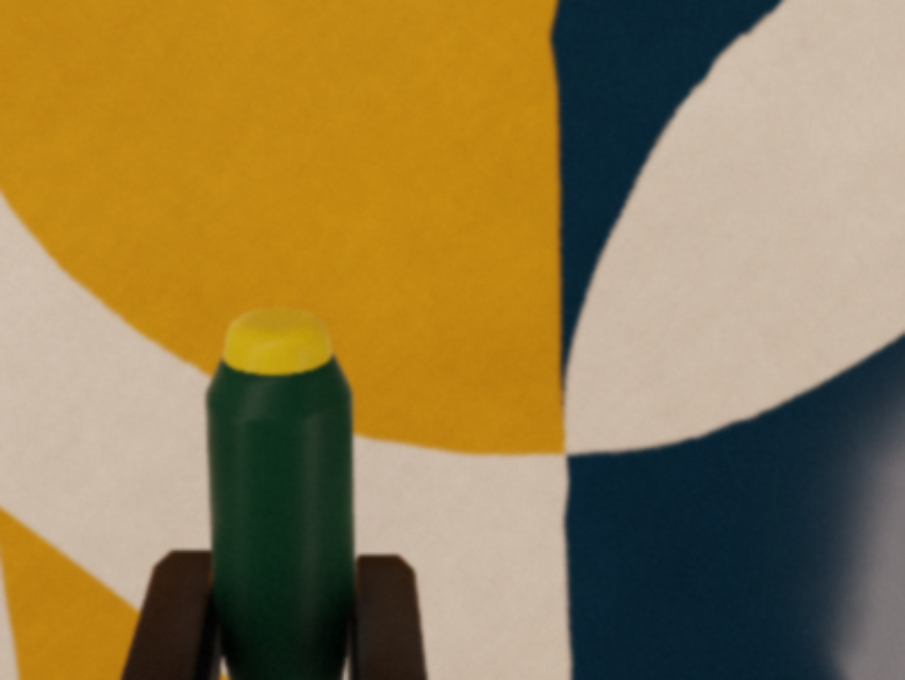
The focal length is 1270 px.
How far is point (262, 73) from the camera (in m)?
0.33
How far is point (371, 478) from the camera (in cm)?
36.2
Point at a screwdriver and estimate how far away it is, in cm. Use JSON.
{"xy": [253, 440], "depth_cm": 17.9}
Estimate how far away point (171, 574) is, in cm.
19.7
